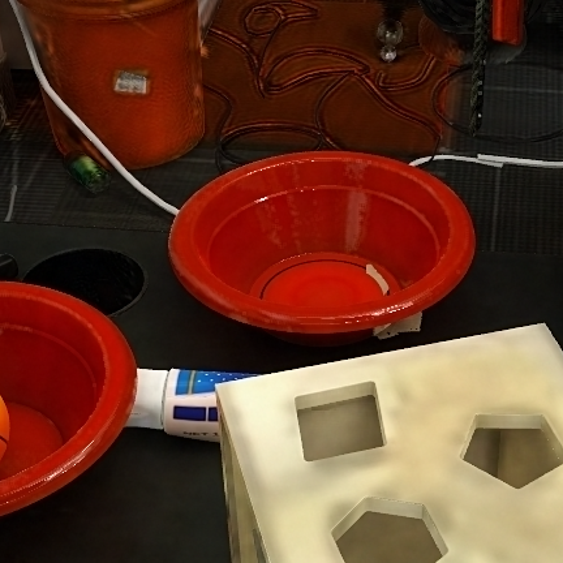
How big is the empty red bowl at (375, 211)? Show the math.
True size: about 17.2 cm
Edge pixels: (168, 248), (474, 248)
Size in the image = 474 - 168 = 306 px
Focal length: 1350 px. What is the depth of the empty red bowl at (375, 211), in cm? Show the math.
Distance = focal length * true size / size in the image = 1350 * 17.2 / 306 = 75.9 cm
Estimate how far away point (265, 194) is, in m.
0.831
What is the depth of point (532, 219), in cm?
219.8
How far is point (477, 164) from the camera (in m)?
2.328
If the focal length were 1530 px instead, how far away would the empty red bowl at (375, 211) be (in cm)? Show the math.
Distance = focal length * true size / size in the image = 1530 * 17.2 / 306 = 86.0 cm
